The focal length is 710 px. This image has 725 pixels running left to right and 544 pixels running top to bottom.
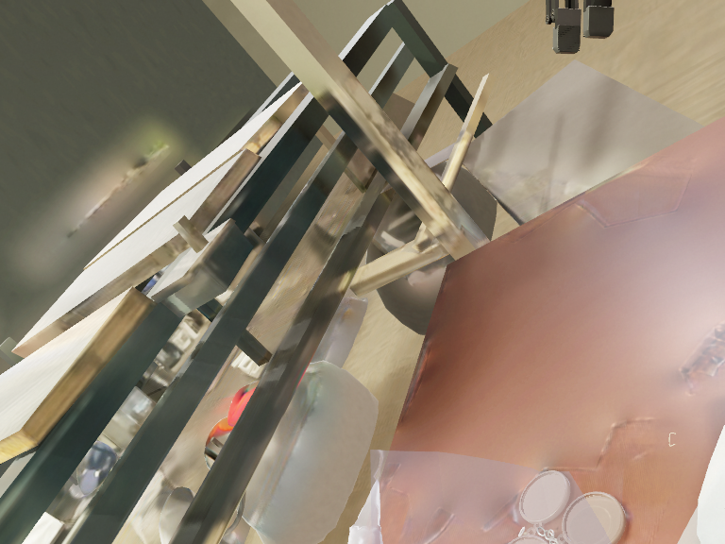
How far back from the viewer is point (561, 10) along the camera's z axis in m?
0.512

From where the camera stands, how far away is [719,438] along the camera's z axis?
0.435 metres

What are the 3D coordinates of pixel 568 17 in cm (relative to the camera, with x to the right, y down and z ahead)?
(14.9, -18.4, 51.3)

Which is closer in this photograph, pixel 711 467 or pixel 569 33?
pixel 711 467

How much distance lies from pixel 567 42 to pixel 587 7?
45 millimetres

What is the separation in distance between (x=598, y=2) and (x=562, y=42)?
0.049m

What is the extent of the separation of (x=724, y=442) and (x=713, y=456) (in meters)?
0.011

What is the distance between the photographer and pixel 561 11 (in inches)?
20.14

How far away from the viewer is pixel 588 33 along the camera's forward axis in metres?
0.470

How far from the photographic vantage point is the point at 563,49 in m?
0.513

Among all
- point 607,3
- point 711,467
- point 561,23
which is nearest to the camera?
point 711,467

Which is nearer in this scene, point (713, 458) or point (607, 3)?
point (713, 458)

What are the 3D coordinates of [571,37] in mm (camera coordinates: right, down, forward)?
(151, -170, 514)

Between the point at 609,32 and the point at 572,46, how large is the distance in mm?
45

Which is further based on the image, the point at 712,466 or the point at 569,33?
the point at 569,33

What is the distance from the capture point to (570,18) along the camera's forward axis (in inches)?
20.20

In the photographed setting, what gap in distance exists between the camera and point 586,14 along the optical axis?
1.541ft

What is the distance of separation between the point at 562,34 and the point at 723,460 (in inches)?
12.03

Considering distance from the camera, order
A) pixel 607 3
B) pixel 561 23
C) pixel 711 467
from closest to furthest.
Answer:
pixel 711 467 < pixel 607 3 < pixel 561 23

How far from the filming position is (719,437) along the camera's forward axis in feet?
1.429

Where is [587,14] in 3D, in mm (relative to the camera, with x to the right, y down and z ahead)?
(149, -170, 468)

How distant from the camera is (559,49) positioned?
0.513 metres

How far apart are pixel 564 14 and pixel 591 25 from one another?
5.0 cm
